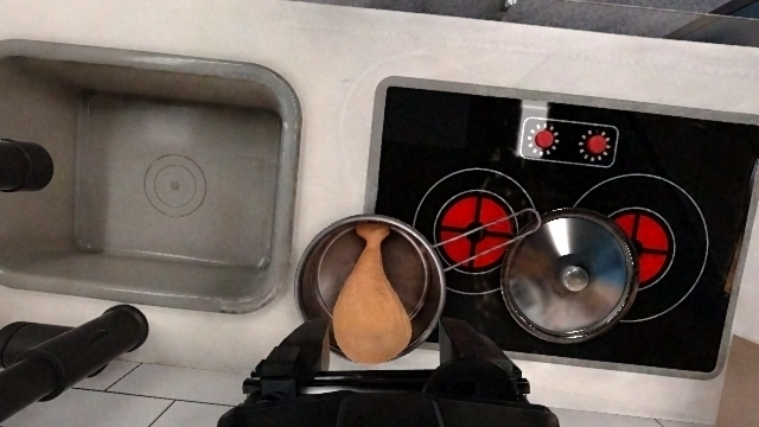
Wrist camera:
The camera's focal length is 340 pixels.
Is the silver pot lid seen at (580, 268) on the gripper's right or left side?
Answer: Right
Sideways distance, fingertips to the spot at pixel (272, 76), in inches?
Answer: Left 3.1 inches
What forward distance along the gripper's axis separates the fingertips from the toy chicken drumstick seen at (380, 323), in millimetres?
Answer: 33 millimetres
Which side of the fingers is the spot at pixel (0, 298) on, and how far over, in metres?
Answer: Left 0.292 metres
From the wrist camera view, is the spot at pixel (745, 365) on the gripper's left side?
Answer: No
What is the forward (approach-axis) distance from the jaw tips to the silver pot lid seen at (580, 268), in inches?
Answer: 2.7 inches
